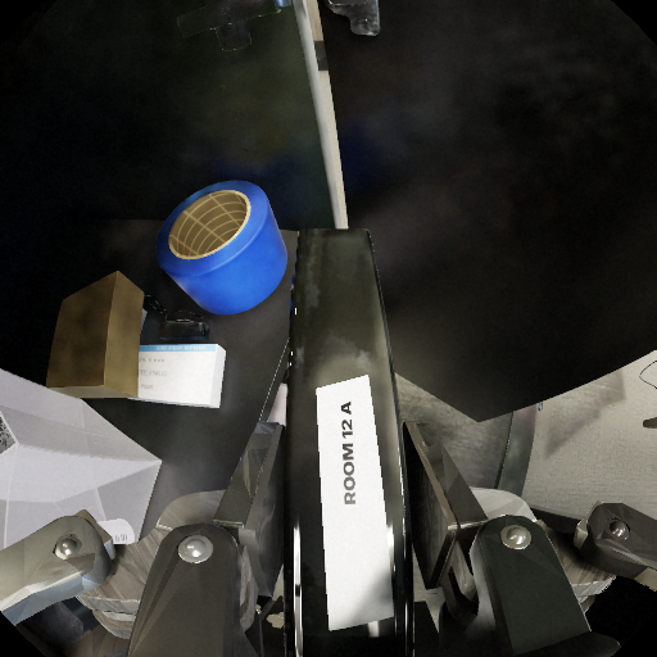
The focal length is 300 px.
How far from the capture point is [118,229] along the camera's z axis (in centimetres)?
37.5

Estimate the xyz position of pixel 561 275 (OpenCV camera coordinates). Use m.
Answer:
(0.168, -0.038, 0.168)

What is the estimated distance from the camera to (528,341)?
25.4cm

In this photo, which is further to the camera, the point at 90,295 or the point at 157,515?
the point at 90,295

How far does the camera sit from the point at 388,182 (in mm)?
210

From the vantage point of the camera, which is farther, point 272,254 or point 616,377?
point 616,377

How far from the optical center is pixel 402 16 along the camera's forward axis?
8.9cm

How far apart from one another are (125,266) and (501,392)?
559 millimetres

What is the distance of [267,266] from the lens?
0.832ft

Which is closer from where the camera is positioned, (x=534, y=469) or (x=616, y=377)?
(x=534, y=469)

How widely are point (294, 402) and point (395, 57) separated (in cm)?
18.1

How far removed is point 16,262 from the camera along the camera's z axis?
0.322 meters

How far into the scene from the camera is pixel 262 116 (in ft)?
0.604

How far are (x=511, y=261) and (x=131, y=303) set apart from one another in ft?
1.133

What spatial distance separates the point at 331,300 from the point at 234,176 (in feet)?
0.792

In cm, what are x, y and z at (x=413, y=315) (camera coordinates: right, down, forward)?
(10.7, -1.7, 36.6)

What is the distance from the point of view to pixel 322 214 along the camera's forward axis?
0.278m
